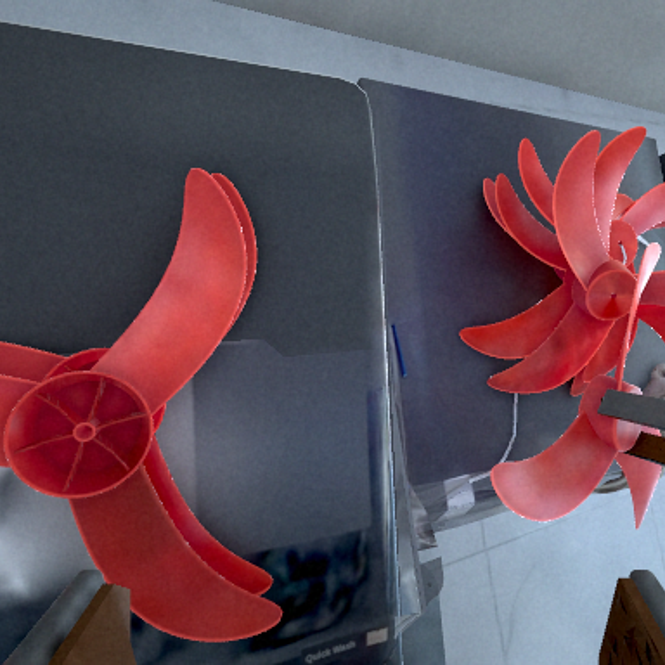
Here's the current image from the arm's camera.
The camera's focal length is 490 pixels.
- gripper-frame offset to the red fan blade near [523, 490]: Right: 0.11 m / down: 0.17 m / forward: 0.25 m.
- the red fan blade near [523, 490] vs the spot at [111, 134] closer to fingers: The red fan blade near [523, 490].
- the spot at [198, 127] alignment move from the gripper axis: Left: 0.16 m / up: 0.10 m.
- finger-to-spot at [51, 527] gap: 0.36 m.
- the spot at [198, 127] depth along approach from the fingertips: 0.37 m.
